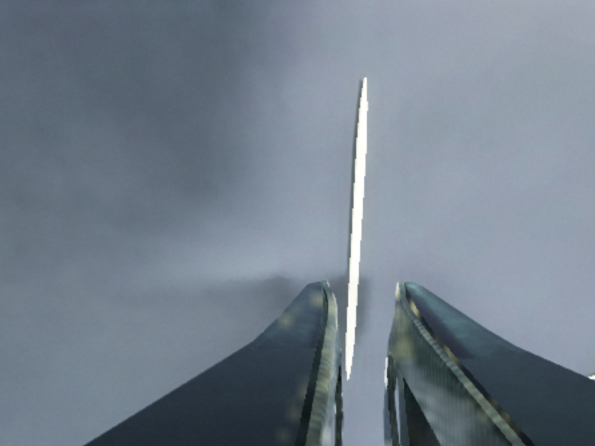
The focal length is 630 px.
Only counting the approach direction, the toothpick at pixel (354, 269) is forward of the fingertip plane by 1.4 cm.
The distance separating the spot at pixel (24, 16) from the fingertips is 6.8 cm.
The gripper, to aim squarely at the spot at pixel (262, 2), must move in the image up.
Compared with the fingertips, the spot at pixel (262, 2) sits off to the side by 1.5 cm left.
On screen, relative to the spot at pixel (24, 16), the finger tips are lower.
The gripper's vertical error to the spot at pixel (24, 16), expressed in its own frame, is 4.5 cm up.
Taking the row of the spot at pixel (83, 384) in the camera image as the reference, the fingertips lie above it.
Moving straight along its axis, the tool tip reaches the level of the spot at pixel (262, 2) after 1.5 cm.
